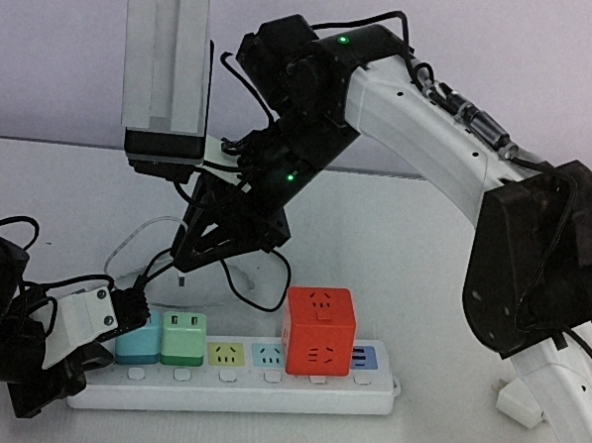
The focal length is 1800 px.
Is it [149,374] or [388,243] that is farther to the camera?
[388,243]

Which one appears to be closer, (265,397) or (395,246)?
(265,397)

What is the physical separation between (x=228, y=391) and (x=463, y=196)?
388mm

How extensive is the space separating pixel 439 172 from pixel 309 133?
16.4 centimetres

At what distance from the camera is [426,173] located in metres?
1.383

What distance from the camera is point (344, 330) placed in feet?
5.369

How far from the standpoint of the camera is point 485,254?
131.3 centimetres

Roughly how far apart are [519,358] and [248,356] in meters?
0.402

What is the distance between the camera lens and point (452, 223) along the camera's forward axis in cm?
193.7

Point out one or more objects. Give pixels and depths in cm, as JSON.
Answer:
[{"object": "white power strip", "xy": [242, 372], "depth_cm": 166.0}, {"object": "red cube plug adapter", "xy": [304, 322], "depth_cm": 163.2}, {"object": "green plug", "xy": [176, 349], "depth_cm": 164.3}]

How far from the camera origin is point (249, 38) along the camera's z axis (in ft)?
5.033

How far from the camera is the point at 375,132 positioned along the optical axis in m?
1.417

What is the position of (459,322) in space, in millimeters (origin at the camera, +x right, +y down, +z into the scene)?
(163, 101, 1799)

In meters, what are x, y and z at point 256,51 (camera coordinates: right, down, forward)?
(-0.034, -0.144, 1.528)

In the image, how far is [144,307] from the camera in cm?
153.7

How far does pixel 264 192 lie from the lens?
4.975ft

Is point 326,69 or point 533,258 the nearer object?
point 533,258

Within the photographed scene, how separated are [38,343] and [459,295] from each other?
1.612 ft
